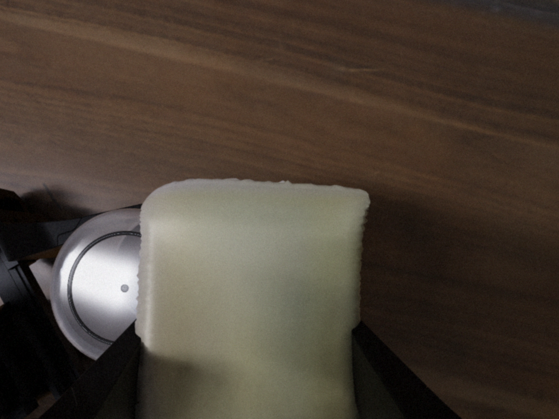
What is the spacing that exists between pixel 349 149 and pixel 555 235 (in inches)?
5.82

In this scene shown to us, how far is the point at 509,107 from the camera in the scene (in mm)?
279

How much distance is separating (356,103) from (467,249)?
12.2 cm

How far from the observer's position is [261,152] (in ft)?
0.860

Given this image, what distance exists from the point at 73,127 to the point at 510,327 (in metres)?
0.319

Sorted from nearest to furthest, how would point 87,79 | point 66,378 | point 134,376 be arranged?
point 134,376
point 66,378
point 87,79

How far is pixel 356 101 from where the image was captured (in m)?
0.270

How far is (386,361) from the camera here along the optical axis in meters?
0.112

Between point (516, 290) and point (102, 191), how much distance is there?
28.2cm

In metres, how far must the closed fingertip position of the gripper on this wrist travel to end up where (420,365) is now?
0.176

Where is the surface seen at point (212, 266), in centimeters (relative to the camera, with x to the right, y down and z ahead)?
(-2.2, 1.8, 12.2)

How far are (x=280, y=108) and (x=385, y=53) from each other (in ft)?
0.268

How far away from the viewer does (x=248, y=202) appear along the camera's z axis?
0.409 feet

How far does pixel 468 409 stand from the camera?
264 millimetres

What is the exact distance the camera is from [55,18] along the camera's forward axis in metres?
0.255

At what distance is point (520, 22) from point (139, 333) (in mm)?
314

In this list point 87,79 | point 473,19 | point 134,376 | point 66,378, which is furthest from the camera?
point 473,19

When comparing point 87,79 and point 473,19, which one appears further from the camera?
point 473,19

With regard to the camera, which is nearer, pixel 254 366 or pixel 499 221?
pixel 254 366

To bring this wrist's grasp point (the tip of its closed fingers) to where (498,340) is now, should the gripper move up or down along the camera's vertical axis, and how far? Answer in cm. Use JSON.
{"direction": "down", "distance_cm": 4.5}

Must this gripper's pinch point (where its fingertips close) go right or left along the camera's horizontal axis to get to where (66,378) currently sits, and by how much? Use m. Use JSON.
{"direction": "left", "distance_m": 0.105}

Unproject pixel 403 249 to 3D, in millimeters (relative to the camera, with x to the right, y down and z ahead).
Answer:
(82, 27, 267)

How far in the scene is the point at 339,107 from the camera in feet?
0.881

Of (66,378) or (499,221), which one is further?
(499,221)

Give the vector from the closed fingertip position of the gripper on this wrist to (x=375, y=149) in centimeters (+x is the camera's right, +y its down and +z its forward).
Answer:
(7.6, -8.1, 13.5)

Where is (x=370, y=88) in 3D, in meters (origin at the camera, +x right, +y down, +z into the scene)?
(0.061, -0.082, 0.271)

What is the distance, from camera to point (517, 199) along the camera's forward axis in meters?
0.275
